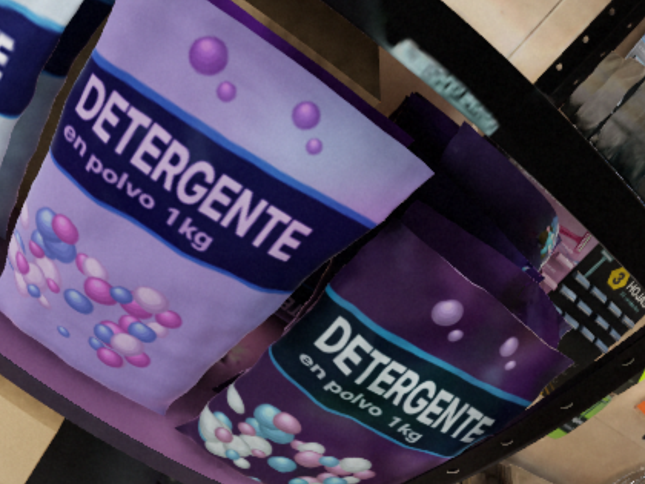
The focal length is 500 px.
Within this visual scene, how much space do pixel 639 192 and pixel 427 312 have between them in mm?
147

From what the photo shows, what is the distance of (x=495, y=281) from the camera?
36.9cm

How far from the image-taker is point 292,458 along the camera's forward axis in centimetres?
37.2

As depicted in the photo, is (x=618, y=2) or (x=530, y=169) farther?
(x=618, y=2)

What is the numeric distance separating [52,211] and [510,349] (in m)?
0.311

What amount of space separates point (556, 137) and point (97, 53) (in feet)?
0.768

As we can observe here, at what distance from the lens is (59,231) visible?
282 mm

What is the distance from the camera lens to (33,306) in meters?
0.322

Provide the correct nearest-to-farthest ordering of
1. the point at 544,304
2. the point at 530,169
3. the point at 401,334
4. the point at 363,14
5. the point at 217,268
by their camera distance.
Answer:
1. the point at 363,14
2. the point at 530,169
3. the point at 217,268
4. the point at 401,334
5. the point at 544,304

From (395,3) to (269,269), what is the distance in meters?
0.166

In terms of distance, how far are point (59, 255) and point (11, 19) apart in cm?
15.0

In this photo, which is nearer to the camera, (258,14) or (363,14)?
(363,14)

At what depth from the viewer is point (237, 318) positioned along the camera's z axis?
31.2 cm

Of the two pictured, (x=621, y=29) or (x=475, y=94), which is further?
(x=621, y=29)

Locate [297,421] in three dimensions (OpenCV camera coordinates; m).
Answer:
(-0.018, 0.129, 0.346)

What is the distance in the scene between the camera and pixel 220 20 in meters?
0.225

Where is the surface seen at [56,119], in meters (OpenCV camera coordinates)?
(-0.231, -0.102, 0.382)

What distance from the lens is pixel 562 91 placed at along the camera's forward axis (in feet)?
1.850

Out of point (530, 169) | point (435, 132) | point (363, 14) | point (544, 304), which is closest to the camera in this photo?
point (363, 14)

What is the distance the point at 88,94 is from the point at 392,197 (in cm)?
17.7

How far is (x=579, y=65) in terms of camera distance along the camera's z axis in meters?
0.557

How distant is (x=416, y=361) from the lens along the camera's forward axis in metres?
0.322

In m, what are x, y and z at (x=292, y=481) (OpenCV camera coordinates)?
(-0.025, 0.202, 0.389)
